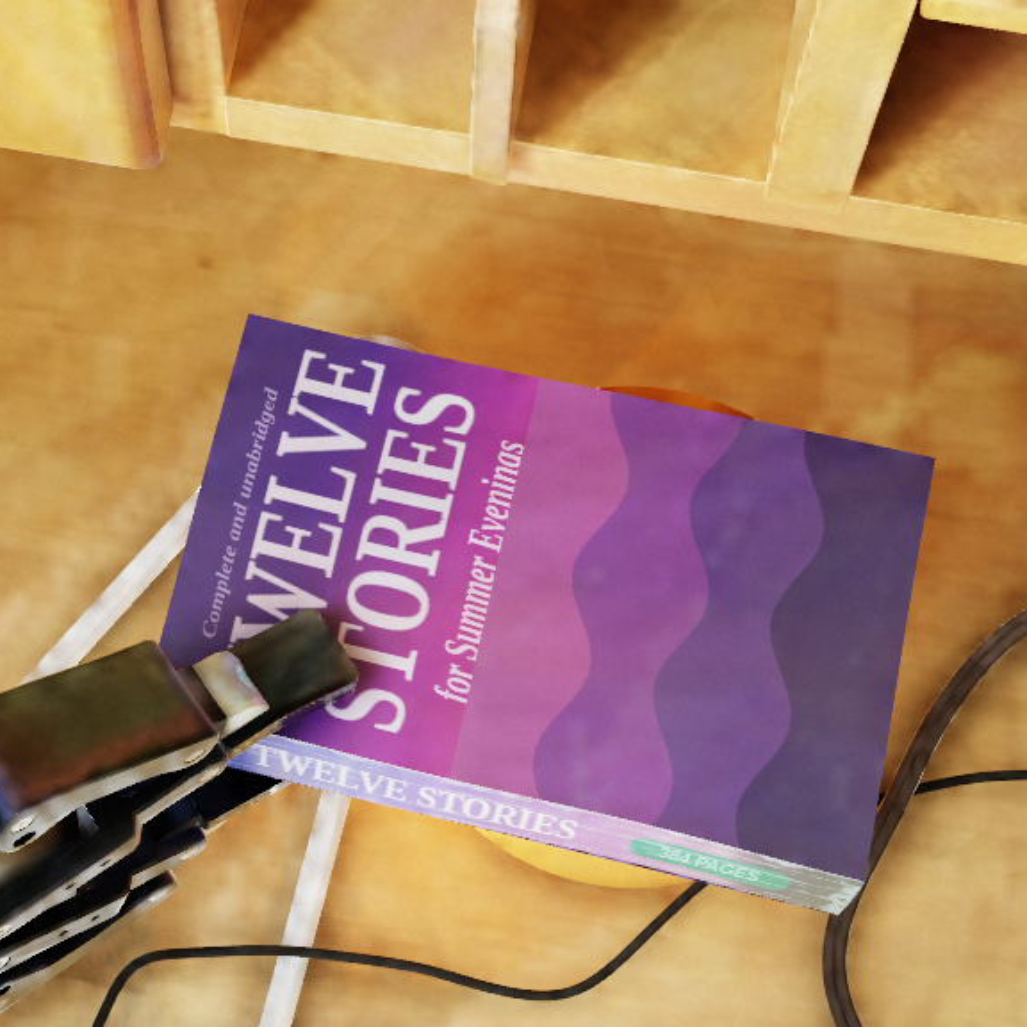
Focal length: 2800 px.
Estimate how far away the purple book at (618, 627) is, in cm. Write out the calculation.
Physical size ≈ 16.9 cm
Edges: (189, 531), (896, 689)
Apparent size = √((896 - 189)² + (689 - 531)²) = 724 px
Distance = focal length · physical size / apparent size = 2800 · 16.9 / 724 = 65.4 cm
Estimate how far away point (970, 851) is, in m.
0.72
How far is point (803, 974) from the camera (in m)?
0.71
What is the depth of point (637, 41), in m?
0.62
